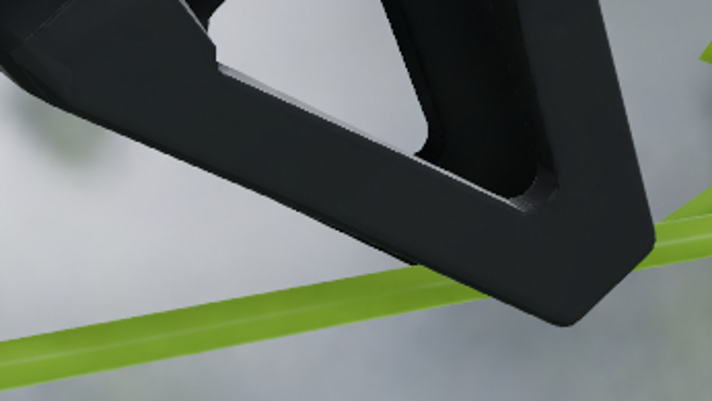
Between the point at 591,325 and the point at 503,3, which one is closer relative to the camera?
the point at 503,3

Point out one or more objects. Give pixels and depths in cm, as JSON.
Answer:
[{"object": "green sprig", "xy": [11, 358], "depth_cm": 43.4}]

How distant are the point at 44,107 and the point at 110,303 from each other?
4.1 centimetres

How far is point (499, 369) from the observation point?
639mm

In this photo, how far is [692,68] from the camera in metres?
0.680

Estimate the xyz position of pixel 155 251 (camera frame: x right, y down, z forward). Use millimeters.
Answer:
(-32, 8, 649)

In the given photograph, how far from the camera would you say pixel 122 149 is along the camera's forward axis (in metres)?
0.662

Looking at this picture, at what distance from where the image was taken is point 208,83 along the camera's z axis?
40.5 centimetres

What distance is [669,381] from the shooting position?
25.18 inches

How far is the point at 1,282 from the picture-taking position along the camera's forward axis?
0.643 m

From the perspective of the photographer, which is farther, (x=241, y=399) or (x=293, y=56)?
(x=293, y=56)

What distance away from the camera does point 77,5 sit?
1.289ft

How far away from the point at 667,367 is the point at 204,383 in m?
0.073

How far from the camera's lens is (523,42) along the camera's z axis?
16.78 inches

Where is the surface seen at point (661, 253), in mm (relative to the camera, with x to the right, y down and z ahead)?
(35, 6, 466)

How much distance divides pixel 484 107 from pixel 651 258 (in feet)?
0.086
